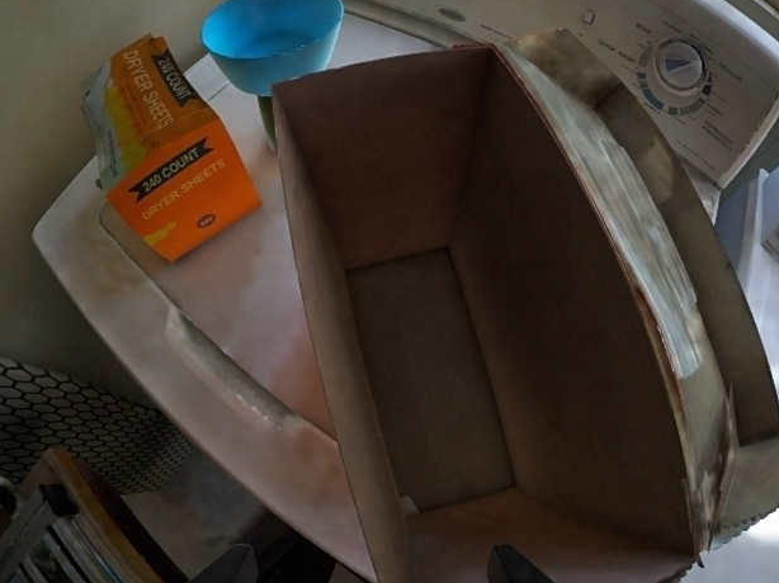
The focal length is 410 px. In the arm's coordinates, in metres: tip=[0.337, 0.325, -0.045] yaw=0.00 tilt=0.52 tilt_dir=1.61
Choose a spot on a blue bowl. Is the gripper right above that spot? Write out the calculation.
Blue bowl: at (277, 25)
Going straight down, the gripper lands at: (375, 534)
Error right in the picture ≈ -0.092 m
Error up in the picture ≈ 0.371 m
Picture right, in the arm's axes = (cos(yaw), sin(yaw)) = (cos(0.00), sin(0.00)) = (1.000, 0.000)
Picture up, in the arm's axes = (-sin(yaw), cos(yaw)) = (0.000, 1.000)
Move = error right × picture right + error up × picture up = -0.092 × (1.000, 0.000) + 0.371 × (0.000, 1.000) = (-0.092, 0.371) m
Goal = tip + move = (0.337, 0.325) + (-0.092, 0.371) = (0.245, 0.696) m
Length of the move = √((-0.092)² + 0.371²) = 0.382 m
Lined up (within 0.02 m)? 0.382 ≥ 0.02, so no
